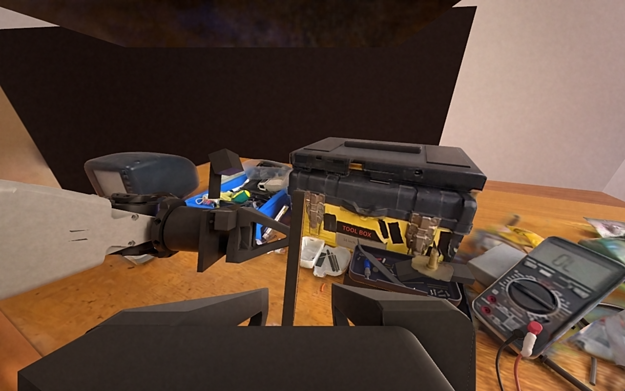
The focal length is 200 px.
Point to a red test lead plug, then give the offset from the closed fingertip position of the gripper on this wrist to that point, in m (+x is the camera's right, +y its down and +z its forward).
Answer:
[535,329], offset (0.285, 0.107, 0.129)

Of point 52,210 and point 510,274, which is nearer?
point 52,210

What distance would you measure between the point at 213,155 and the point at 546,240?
19.69 inches

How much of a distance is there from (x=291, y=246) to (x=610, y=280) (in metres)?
0.412

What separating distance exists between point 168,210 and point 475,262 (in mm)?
506

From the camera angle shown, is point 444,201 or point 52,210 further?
point 444,201

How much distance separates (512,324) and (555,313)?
51mm

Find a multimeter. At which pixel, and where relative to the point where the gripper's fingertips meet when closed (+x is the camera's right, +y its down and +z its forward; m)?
[567,274], offset (0.361, 0.051, 0.158)

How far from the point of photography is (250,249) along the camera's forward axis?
0.243 metres

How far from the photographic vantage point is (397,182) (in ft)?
1.171

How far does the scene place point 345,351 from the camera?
0.035 metres

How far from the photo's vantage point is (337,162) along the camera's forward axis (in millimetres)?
391

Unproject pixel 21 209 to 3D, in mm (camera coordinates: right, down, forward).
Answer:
(-222, 11, 149)

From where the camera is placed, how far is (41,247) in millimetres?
160

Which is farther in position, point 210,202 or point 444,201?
point 210,202

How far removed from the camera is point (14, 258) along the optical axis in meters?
0.149

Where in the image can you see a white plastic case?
[312, 248]

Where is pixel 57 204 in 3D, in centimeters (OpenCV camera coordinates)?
(-21.6, 0.8, 16.6)

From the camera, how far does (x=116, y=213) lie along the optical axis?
8.21 inches

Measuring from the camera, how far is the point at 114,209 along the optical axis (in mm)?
207
